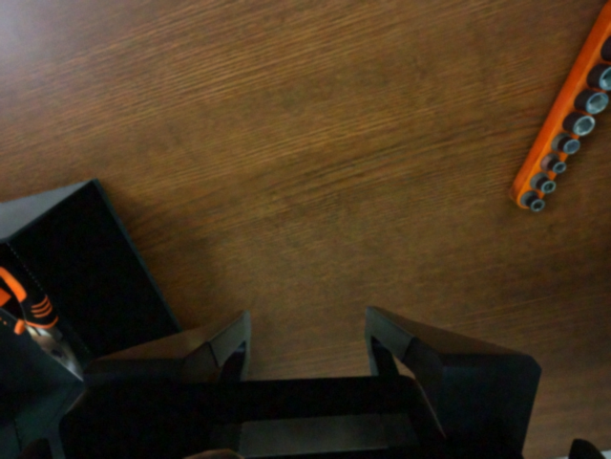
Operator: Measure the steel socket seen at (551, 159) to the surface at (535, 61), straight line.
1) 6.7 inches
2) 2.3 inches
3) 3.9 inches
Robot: 2
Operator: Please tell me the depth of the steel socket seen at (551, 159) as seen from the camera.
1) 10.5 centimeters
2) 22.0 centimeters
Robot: 2
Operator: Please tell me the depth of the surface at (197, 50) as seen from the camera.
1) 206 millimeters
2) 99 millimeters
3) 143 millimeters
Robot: 1
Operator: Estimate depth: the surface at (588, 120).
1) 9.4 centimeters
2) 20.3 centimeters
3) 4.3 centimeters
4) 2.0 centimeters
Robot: 2
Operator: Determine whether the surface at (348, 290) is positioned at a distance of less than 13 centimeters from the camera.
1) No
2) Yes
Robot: 1
